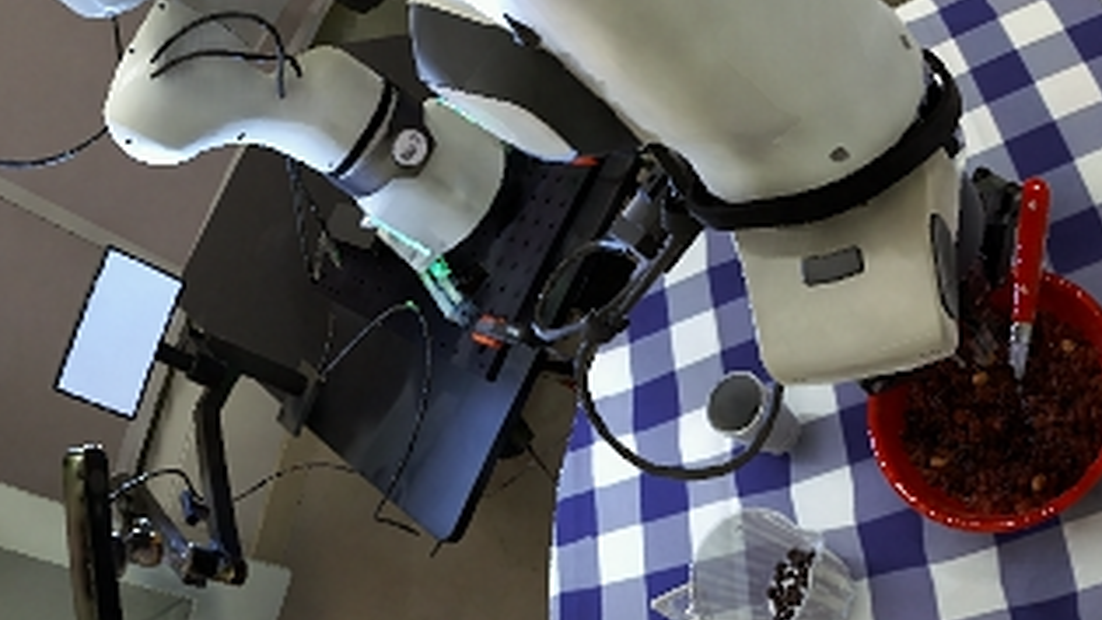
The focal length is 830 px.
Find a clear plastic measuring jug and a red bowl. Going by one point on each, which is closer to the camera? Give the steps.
Clear plastic measuring jug: at (739, 558), depth ≈ 52.9 cm
Red bowl: at (1082, 302), depth ≈ 44.0 cm
Compare the depths: 44.0 < 52.9
Closer to the camera: red bowl
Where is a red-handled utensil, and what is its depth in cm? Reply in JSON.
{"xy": [1040, 201], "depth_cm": 44.5}
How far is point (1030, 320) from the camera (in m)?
0.46
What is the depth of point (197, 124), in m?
0.60
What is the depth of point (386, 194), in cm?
76.9
